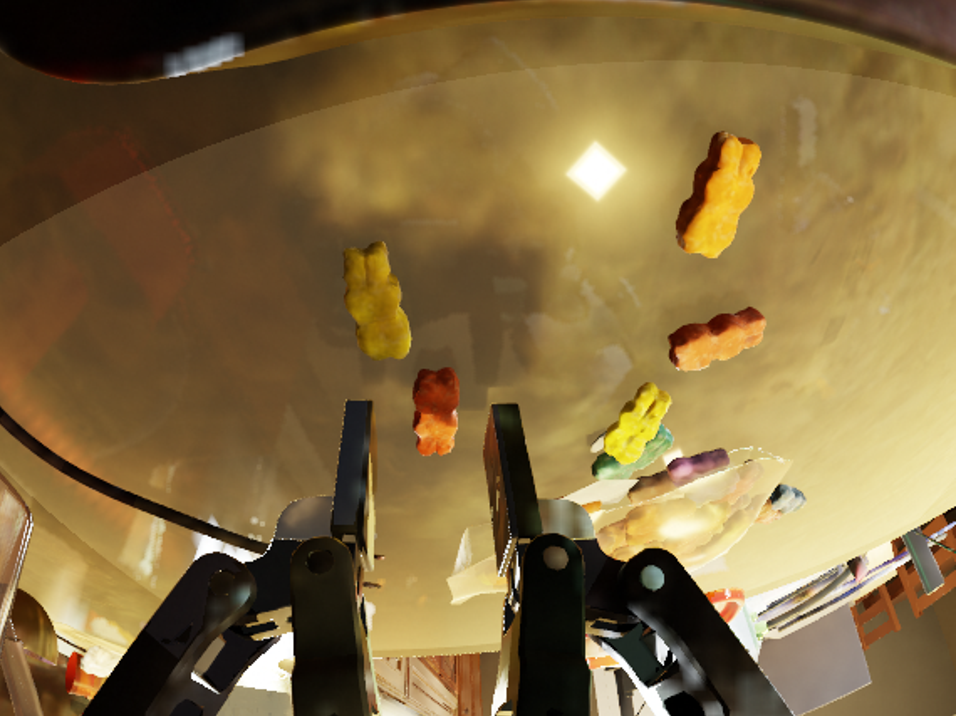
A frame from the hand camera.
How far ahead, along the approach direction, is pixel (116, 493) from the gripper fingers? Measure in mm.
8
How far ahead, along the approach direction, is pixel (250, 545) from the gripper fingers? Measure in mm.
8
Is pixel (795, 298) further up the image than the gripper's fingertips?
yes
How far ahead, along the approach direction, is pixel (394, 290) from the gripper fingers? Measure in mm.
6
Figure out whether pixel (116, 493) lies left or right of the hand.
left
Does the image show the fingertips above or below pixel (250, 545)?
above
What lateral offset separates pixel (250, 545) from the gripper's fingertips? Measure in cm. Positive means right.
-7.7
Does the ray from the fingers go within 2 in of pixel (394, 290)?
yes
